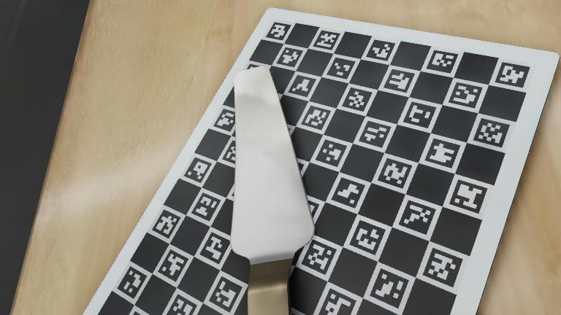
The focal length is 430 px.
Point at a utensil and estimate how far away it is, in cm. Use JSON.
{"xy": [286, 219], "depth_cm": 24.5}
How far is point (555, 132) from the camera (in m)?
0.230
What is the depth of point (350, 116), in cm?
26.6
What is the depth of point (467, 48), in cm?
26.2
